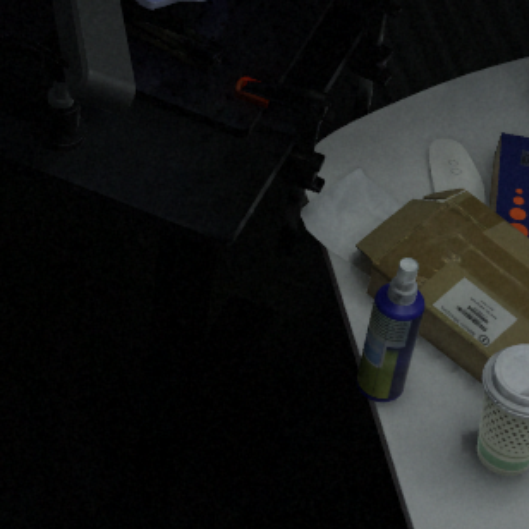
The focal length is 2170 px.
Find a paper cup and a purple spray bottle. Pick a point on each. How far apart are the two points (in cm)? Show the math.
Paper cup: pixel (521, 445), depth ≈ 216.6 cm
Purple spray bottle: pixel (389, 363), depth ≈ 219.7 cm
Offset across the image ≈ 15.6 cm
Depth offset = 219.7 - 216.6 = 3.1 cm
Distance = √(offset across the image² + depth offset²) = √(15.6² + 3.1²) = 15.9 cm
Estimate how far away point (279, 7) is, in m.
2.397
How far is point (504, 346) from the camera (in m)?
2.262
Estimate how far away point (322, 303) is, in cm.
329.9
